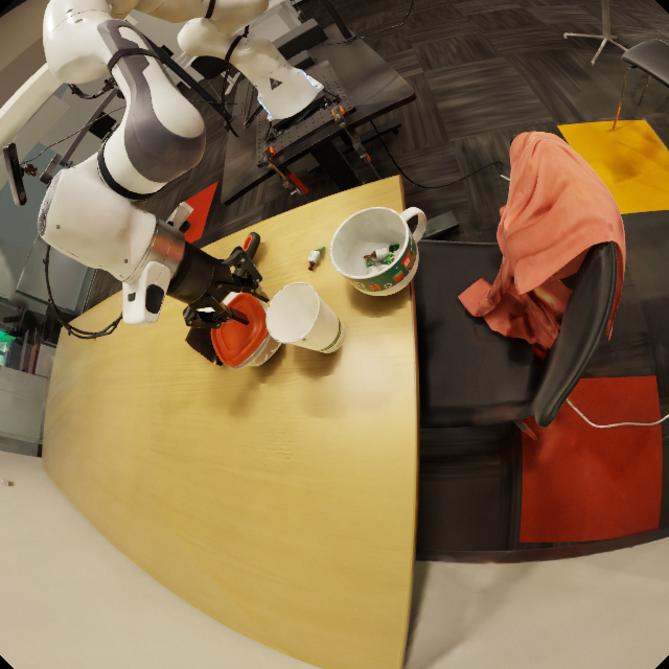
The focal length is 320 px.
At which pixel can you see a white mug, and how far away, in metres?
(363, 234), 0.493 metres

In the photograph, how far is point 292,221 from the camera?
0.66 m

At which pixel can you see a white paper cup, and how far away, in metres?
(317, 321), 0.413 metres

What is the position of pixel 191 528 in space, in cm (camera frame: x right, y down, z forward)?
(-30.1, 40.9, 54.1)

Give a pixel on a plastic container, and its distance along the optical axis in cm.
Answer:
[260, 352], 49.7 cm

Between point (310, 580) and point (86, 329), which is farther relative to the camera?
point (86, 329)

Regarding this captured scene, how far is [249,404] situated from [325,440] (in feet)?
0.57

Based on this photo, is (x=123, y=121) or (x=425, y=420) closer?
(x=123, y=121)

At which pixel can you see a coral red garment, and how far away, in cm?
(544, 197), 34.4 cm

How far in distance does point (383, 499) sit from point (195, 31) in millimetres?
1005

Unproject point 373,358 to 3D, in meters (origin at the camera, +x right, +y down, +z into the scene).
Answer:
(0.058, 0.035, 0.470)

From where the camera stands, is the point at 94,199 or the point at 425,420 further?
the point at 425,420

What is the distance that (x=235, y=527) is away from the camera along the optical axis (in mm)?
492

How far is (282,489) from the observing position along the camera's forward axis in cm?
47.3

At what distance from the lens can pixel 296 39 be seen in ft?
3.03

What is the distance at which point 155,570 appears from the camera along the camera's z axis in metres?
0.56

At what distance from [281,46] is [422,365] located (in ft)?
4.49

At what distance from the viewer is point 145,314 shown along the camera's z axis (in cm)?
30.7

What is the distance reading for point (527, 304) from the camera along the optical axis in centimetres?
52.9

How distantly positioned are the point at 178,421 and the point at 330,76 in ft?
3.47

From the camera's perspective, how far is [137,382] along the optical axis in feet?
2.58
